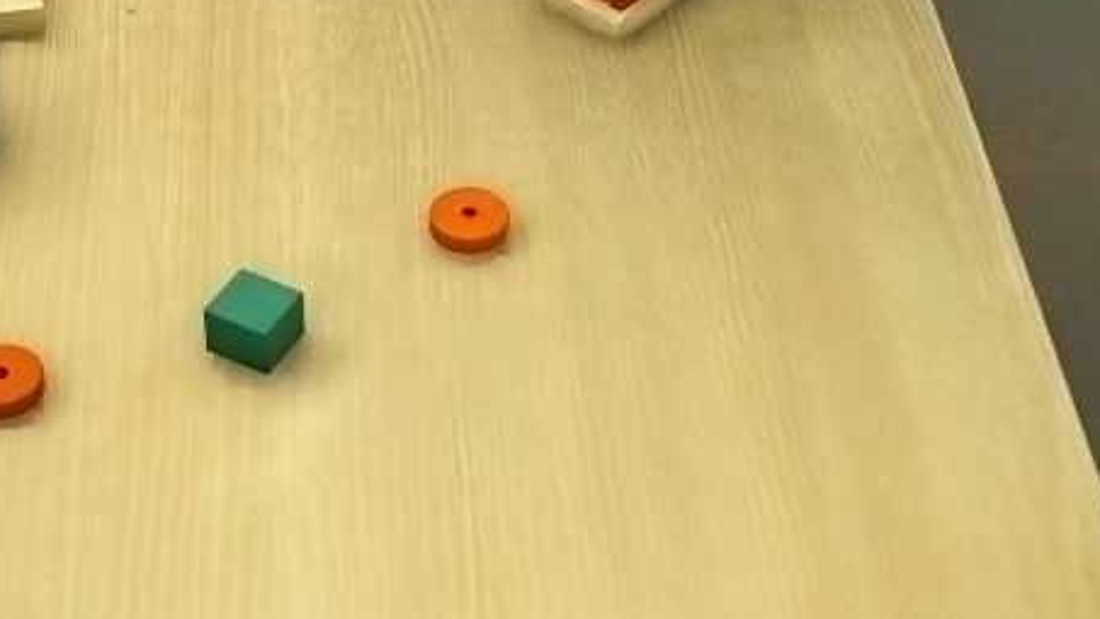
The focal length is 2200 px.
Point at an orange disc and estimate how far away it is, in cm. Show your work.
Pixel: (469, 226)
Edges: (430, 220), (509, 220)
Apparent size = 509 - 430 = 79 px
Physical size ≈ 3.6 cm
Depth = focal length × physical size / apparent size = 2200 × 3.6 / 79 = 100.3 cm
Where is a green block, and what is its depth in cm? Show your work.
Pixel: (248, 319)
Edges: (210, 303), (298, 339)
Apparent size = √((298 - 210)² + (339 - 303)²) = 95 px
Physical size ≈ 4.3 cm
Depth = focal length × physical size / apparent size = 2200 × 4.3 / 95 = 99.6 cm
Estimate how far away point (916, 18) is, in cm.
113.2
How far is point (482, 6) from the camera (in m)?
1.135
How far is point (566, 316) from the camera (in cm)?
97.8
